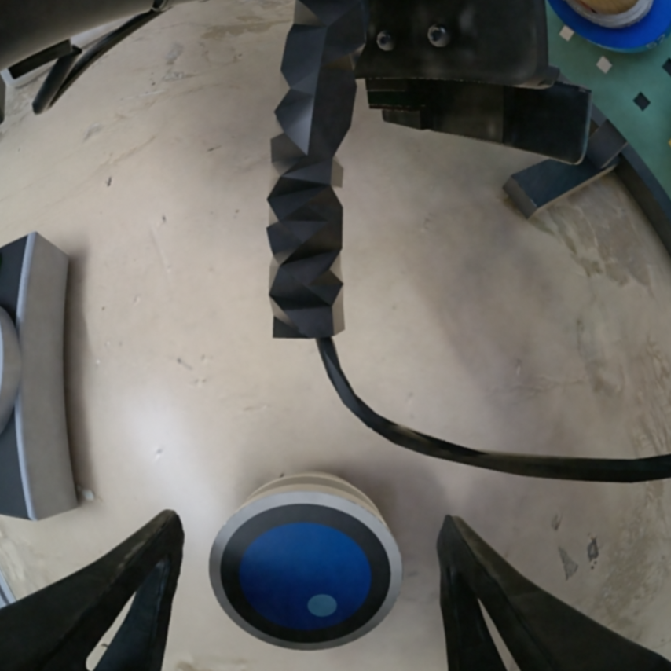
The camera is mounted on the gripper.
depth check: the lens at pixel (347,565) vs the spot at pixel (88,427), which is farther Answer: spot at pixel (88,427)
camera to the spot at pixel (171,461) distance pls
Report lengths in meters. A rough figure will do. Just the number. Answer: 0.13
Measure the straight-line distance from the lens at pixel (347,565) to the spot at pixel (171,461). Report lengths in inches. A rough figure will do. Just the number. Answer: 3
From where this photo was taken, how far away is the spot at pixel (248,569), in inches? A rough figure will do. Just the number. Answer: 3
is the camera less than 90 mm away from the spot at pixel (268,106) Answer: No
